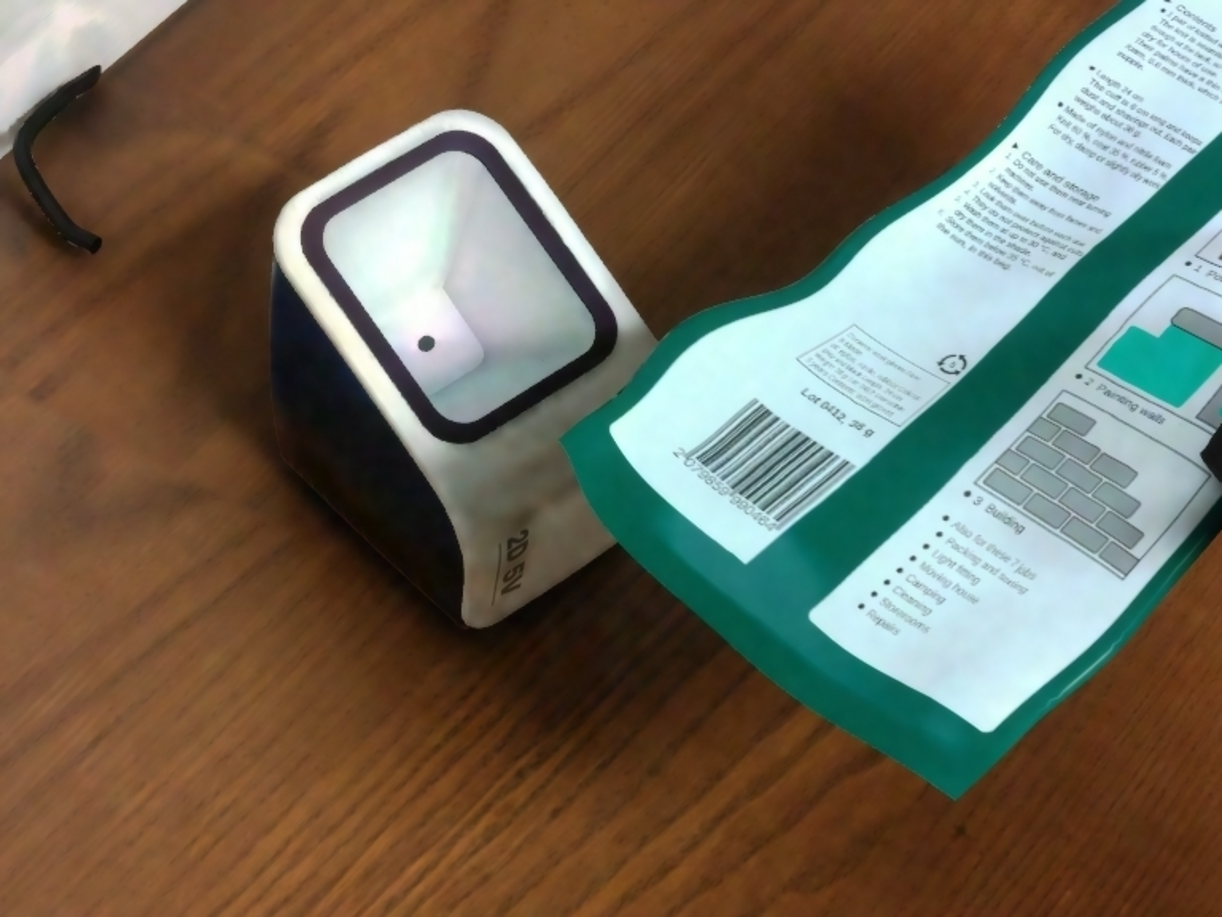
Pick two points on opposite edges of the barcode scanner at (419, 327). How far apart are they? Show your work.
Physical size ≈ 14.0 cm
Endpoints: (318, 181), (585, 565)
Size in pixels = sqrt((585 - 318)^2 + (565 - 181)^2) = 468 px
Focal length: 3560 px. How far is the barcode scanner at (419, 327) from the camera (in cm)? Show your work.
Distance from the camera = focal length * physical size / size in pixels = 3560 * 14.0 / 468 = 106.5 cm
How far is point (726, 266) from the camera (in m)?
1.152
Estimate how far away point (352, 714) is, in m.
1.031
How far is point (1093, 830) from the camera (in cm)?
104.5
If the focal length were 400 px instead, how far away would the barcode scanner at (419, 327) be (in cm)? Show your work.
Distance from the camera = focal length * physical size / size in pixels = 400 * 14.0 / 468 = 12.0 cm
